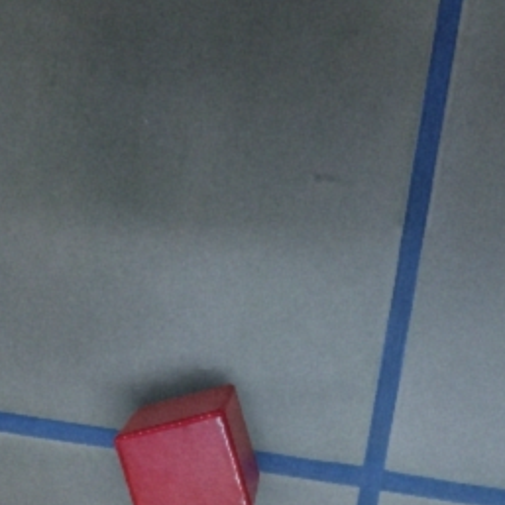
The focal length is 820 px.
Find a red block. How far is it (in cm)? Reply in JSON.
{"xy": [166, 441], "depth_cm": 34.2}
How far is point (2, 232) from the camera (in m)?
0.381
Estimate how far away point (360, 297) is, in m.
0.383
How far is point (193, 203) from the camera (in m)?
0.378
